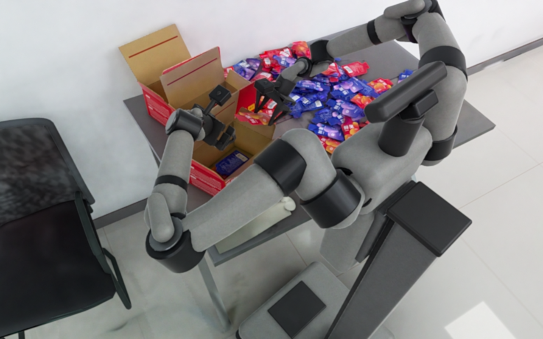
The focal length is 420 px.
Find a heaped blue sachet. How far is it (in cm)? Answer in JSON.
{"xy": [323, 131], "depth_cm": 154.5}
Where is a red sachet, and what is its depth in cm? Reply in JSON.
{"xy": [259, 118], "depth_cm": 123.0}
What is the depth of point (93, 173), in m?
1.817
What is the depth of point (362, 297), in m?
1.087
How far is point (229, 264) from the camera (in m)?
2.025
